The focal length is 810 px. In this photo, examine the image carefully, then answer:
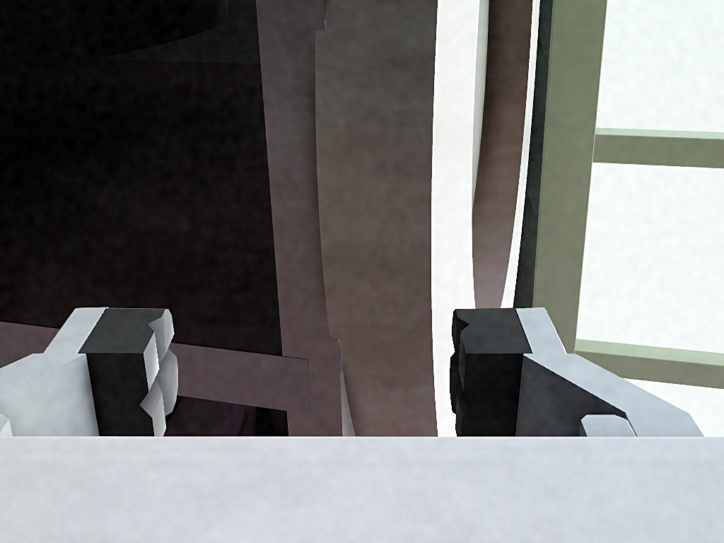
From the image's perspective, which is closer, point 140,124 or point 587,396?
point 587,396

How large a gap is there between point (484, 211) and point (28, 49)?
0.928ft

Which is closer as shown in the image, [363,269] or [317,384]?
[363,269]

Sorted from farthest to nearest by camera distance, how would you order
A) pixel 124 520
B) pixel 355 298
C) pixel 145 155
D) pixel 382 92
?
pixel 145 155 > pixel 355 298 > pixel 382 92 > pixel 124 520

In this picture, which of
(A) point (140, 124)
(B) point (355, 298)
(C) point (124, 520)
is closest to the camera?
(C) point (124, 520)

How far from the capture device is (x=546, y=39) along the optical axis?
66.0 centimetres

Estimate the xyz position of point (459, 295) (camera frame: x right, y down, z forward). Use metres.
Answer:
(0.031, 0.007, 0.255)

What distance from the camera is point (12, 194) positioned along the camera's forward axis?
35.7 cm

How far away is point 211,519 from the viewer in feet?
0.231

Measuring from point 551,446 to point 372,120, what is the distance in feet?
0.390

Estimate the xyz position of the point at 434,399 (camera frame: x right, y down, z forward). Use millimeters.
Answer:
(20, 35, 221)

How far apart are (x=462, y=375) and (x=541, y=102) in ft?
1.966

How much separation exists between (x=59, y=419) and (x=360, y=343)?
0.363 feet

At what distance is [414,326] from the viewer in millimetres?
207

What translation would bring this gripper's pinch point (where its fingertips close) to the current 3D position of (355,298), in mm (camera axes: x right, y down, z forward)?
(7, -5, 71)

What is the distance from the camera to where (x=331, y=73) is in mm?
186

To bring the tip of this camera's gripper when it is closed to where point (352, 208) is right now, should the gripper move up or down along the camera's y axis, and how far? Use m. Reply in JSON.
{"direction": "up", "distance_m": 0.027}

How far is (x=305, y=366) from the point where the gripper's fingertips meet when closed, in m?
0.088

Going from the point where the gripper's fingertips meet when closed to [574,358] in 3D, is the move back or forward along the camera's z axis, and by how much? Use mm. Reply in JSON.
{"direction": "back", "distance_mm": 23}

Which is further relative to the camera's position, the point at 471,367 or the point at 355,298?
the point at 355,298

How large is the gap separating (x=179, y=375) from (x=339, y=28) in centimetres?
11.1

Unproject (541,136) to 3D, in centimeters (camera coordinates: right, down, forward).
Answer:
(15.5, -11.6, 69.2)

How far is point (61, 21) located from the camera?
0.279 m

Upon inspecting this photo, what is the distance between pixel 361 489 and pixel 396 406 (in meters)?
0.155

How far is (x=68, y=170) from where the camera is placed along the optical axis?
0.389 meters

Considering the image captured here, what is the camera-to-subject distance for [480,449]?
0.263ft

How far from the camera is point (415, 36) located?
0.179m
